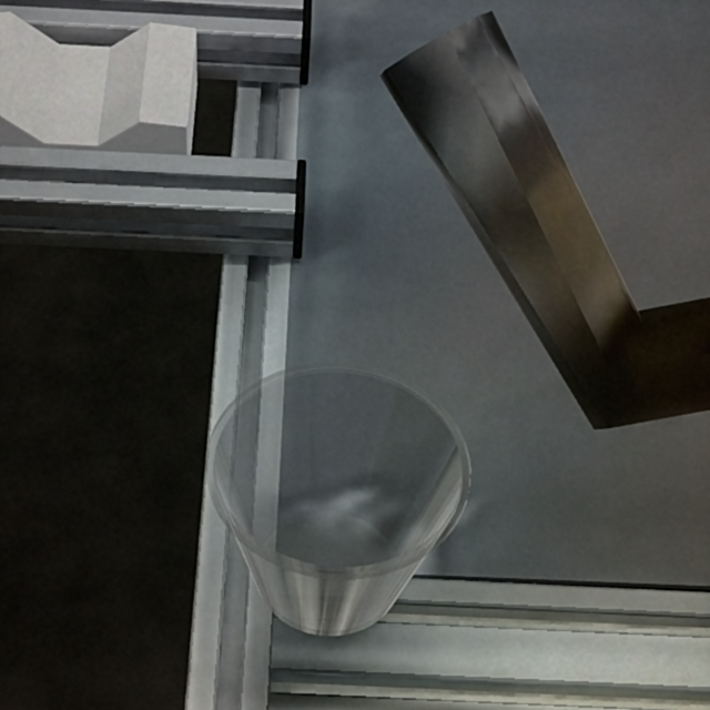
how far away is the clear cup located at 322,511 from the surface at 46,243
Answer in cm. No need to be exact.
Answer:
17
how far away is the surface at 505,436 from the surface at 124,174
Answer in cm. No need to be exact.
Answer:
19
how far away is the surface at 202,189 from the surface at 681,545
Answer in cm. No need to be exact.
Answer:
24
how far away is the surface at 190,510 from the surface at 202,405
Answer in cm. No need to be exact.
Answer:
11
the depth at the clear cup located at 322,511 in cm? No need to be exact.
Answer:
68
Which sits in front relative to the camera, the surface at 202,189 or the surface at 202,405?
Answer:
surface at 202,189
Checking: how far is the surface at 190,510 from my camera right now in cm? No need to be exact.
Answer:
156
Is the surface at 681,545 out past 100cm from the camera? (yes/no)
Answer:
no
